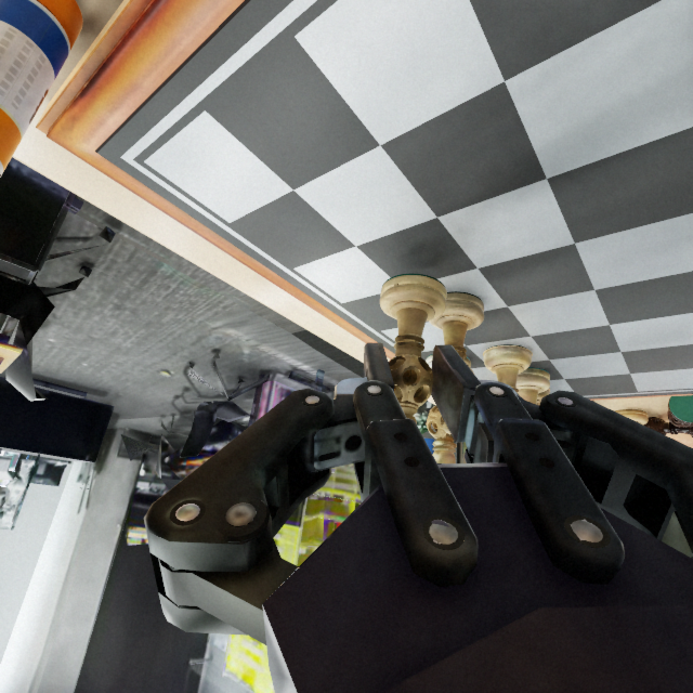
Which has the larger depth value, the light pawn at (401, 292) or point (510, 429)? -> the light pawn at (401, 292)
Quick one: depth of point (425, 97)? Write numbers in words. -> one hundred nineteen millimetres
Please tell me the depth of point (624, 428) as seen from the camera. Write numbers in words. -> one hundred ten millimetres
